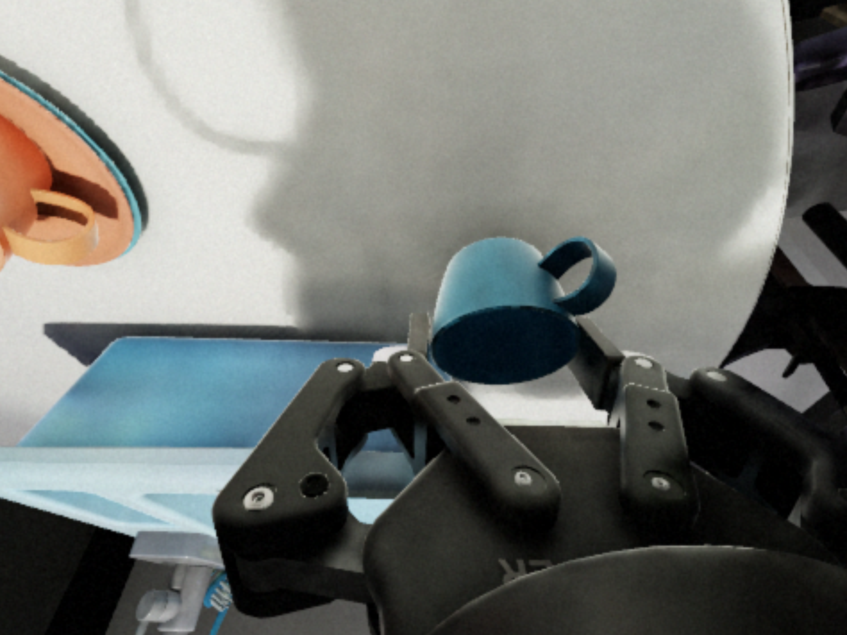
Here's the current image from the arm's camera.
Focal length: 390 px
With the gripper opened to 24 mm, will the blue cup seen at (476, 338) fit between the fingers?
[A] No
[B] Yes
A
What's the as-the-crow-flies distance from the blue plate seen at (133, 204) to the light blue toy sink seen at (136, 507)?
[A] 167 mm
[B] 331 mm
A
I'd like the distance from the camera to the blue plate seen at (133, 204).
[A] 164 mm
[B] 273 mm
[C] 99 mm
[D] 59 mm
A
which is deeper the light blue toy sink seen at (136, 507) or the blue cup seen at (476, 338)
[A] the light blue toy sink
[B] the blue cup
A
